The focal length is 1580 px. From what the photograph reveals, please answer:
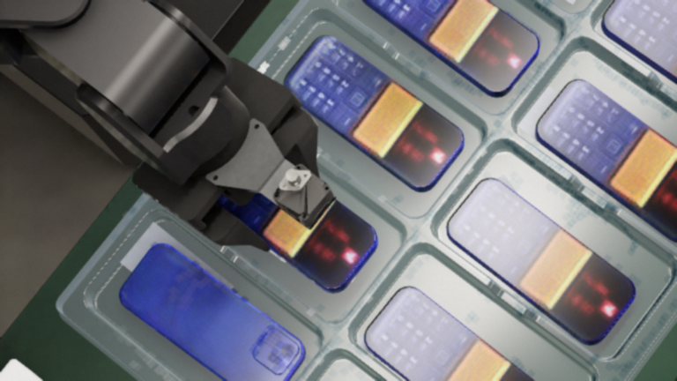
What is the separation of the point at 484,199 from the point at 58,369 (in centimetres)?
31.0

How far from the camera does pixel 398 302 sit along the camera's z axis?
1044mm

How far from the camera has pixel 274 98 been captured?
0.97m

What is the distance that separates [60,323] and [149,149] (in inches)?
8.71

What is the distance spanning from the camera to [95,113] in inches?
35.44

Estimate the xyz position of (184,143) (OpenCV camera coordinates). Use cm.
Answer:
(-9.0, -2.7, 92.0)

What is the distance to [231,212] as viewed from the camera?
1.04m

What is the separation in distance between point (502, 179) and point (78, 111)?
0.69m

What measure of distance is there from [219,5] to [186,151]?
0.75 metres

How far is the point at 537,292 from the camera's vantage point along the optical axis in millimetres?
1038

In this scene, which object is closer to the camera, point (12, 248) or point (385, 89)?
point (385, 89)

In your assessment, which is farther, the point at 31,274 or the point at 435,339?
the point at 31,274

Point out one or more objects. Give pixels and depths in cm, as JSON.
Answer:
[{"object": "blue phone", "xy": [585, 276], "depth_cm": 103.7}]

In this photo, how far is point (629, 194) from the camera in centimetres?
104.8

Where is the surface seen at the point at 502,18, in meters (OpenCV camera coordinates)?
(0.112, -0.118, 1.085)

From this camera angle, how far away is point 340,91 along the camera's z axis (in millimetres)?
1085

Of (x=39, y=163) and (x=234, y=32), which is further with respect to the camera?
(x=39, y=163)

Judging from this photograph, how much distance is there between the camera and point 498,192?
1055 mm
